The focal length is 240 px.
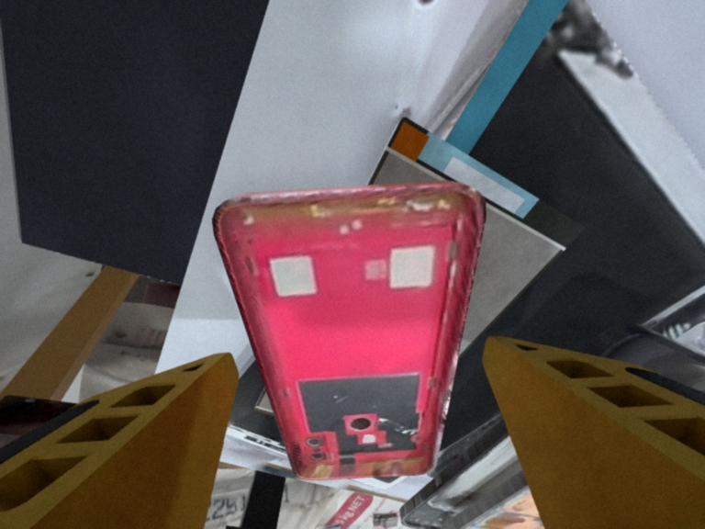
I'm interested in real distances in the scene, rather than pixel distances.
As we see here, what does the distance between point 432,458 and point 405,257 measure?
0.120m

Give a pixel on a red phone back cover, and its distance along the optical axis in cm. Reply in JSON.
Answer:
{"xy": [317, 321], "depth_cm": 9.3}

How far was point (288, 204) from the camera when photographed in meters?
0.072

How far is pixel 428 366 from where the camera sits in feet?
0.344

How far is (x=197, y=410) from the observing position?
6.9 cm

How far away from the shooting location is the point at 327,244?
0.256 feet

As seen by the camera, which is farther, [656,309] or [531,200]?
[656,309]

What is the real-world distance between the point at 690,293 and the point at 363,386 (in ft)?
0.440

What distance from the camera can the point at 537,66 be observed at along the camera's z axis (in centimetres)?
6.2

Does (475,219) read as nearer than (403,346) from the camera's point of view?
Yes

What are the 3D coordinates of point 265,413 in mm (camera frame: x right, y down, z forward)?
(-43, 74, 121)

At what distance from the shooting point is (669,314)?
99 millimetres

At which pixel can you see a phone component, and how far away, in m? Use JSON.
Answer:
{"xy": [518, 248], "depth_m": 0.082}

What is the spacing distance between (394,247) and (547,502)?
0.079 meters

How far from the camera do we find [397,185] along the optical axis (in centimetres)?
6.9

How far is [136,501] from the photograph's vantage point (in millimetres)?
49

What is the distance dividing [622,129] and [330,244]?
3.52 inches

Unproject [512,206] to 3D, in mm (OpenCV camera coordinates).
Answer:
(49, -18, 75)
